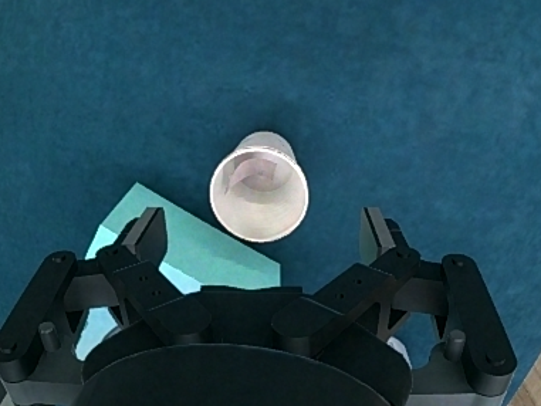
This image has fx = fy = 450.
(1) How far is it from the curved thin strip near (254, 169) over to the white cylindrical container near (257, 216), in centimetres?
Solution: 4.8
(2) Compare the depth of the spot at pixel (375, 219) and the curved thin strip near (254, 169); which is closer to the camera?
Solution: spot at pixel (375, 219)
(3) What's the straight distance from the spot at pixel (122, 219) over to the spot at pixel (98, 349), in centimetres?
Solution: 25.8
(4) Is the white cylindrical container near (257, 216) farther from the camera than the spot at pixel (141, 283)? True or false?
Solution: true
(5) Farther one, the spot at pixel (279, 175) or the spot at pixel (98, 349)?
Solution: spot at pixel (279, 175)
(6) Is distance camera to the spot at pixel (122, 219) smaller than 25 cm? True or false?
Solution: false
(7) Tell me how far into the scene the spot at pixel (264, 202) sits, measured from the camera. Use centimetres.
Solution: 38.6
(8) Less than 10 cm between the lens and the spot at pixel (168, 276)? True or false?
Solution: false
